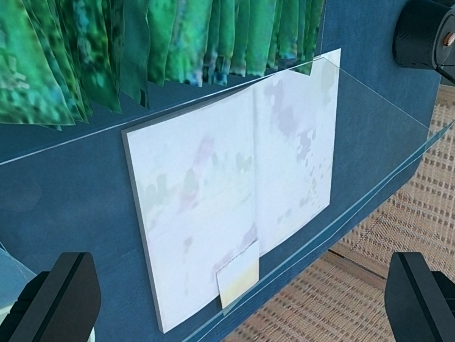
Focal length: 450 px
Is the target, the point at (x=88, y=48), left or right of where the fingers are? left
Question for the scene: gripper goes 20 cm ahead in its facing direction — is the point at (x=88, y=48) still beyond it? (yes/no) No
Which direction, up or down in its own view, must the hand go to point right at the point at (x=88, y=48)? up
